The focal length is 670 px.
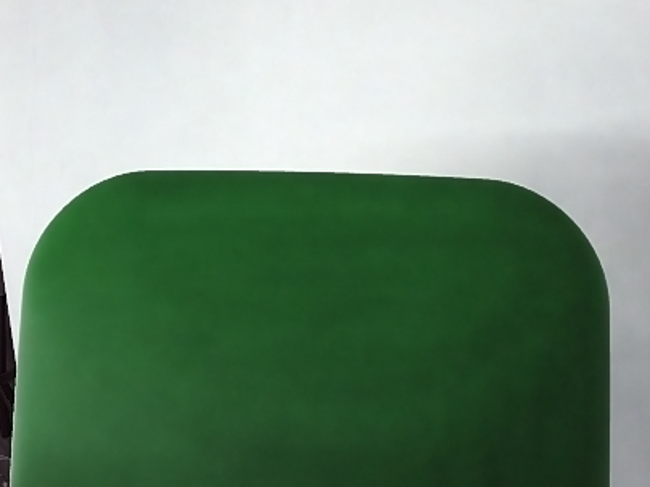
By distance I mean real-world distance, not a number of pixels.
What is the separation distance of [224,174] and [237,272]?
16 millimetres

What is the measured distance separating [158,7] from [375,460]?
0.927 ft

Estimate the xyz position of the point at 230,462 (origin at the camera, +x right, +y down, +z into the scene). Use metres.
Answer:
(-0.012, 0.027, 0.084)

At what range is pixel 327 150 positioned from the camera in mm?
242

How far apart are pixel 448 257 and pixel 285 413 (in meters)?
0.029

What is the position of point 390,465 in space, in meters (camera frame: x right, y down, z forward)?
(0.008, 0.028, 0.082)

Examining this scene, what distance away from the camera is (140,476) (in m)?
0.086

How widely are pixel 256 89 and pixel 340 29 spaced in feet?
0.170

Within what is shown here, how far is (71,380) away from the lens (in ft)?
0.296

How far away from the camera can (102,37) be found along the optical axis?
1.187 feet

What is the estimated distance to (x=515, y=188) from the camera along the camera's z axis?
0.092 meters

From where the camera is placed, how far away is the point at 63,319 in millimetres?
92

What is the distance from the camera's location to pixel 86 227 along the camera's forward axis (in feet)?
0.308

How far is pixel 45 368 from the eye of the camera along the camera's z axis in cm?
9.2

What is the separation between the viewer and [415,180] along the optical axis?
94 millimetres

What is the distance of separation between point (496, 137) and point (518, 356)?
11.6 cm

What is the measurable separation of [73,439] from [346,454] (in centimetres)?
3.6

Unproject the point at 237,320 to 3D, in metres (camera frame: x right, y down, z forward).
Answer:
(-0.011, 0.010, 0.087)
